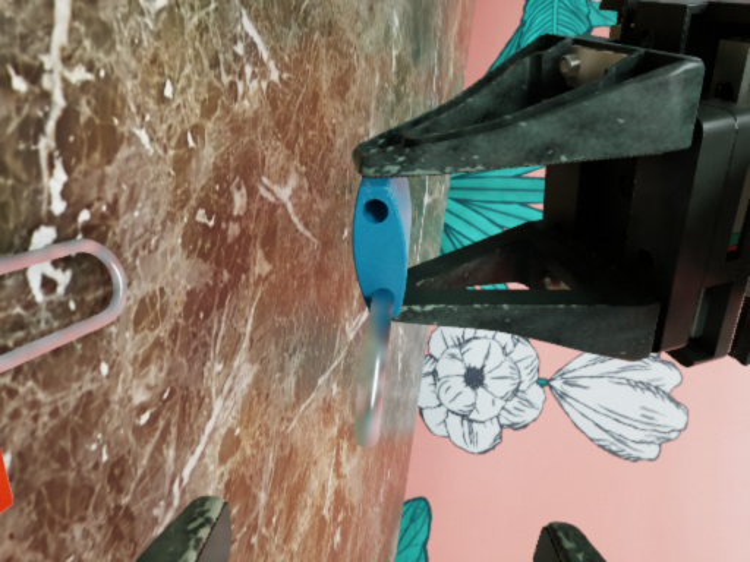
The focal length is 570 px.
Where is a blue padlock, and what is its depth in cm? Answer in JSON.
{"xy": [380, 283], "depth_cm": 15.0}
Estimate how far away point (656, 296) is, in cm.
15.8
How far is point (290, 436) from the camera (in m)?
0.317
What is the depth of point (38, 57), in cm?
15.8
